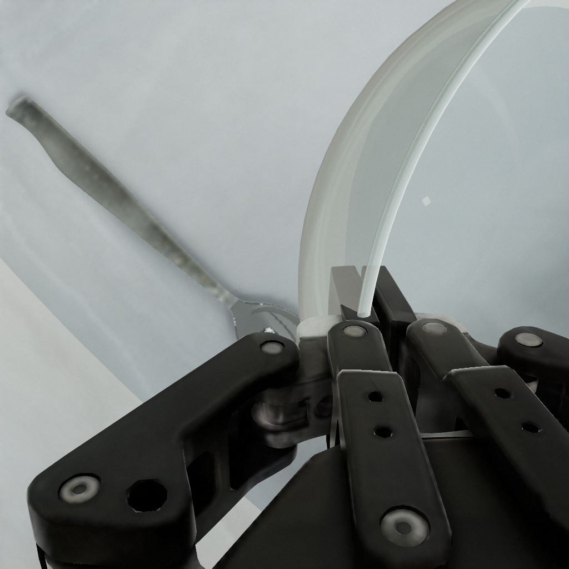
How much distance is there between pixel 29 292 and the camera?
19.7cm

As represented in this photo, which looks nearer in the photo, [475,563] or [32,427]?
[475,563]

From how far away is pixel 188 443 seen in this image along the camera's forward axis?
0.312 feet

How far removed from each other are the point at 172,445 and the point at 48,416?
9.3 cm

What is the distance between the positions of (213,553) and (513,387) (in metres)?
0.145

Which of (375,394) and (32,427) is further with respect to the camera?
(32,427)

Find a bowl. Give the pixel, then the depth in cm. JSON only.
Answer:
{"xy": [432, 56], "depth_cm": 13.7}

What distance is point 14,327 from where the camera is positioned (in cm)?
17.7

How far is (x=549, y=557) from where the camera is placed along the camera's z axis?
2.92 inches

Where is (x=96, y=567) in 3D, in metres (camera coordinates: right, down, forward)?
(-0.026, 0.039, 0.080)

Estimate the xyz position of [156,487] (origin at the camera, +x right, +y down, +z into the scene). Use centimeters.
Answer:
(-1.8, 2.9, 8.3)

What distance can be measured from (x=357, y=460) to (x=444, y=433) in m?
0.023

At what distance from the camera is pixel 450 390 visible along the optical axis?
10.3 centimetres

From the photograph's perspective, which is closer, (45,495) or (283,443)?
(45,495)

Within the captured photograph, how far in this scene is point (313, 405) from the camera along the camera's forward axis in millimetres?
121

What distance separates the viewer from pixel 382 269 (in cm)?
16.2

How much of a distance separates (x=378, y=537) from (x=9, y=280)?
160 millimetres

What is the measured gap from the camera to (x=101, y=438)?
9.2 cm
